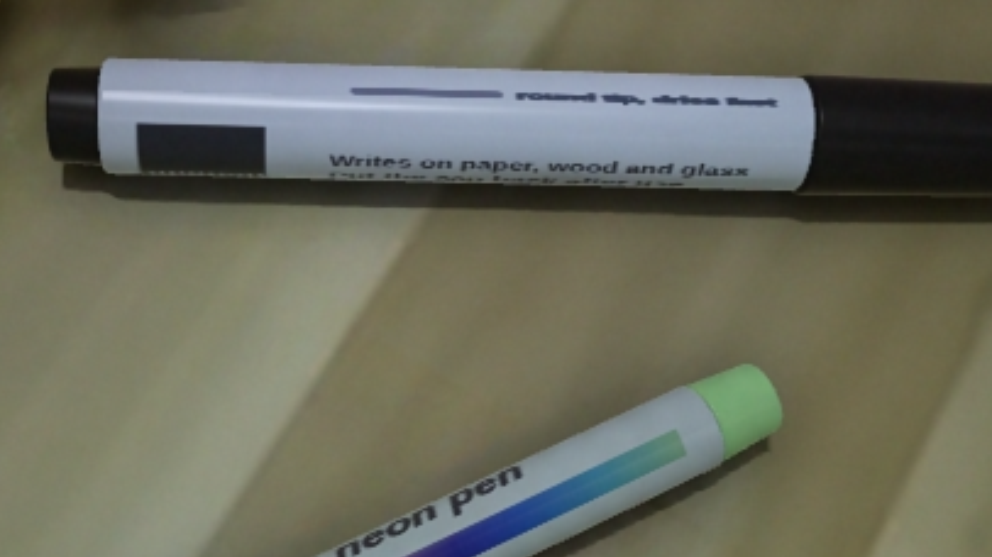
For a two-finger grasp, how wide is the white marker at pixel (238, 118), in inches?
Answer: 0.6
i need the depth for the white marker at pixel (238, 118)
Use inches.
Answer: 8.4
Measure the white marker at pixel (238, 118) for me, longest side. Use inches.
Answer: 4.2
